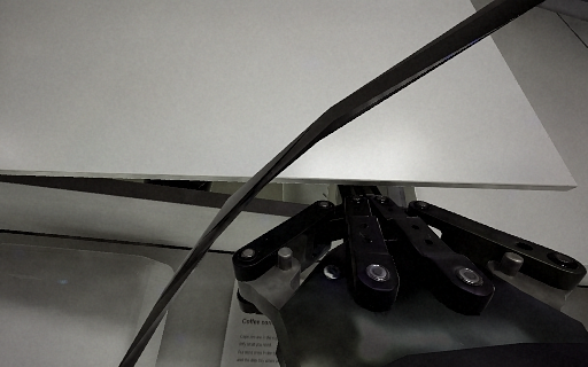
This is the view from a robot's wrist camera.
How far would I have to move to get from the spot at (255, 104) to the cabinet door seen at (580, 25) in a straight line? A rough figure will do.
Around 106 centimetres
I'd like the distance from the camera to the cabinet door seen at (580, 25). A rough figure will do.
Around 64 centimetres
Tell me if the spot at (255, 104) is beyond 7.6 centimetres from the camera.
Yes
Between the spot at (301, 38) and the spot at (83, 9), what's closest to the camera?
The spot at (301, 38)
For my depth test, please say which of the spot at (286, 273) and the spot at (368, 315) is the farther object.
The spot at (286, 273)
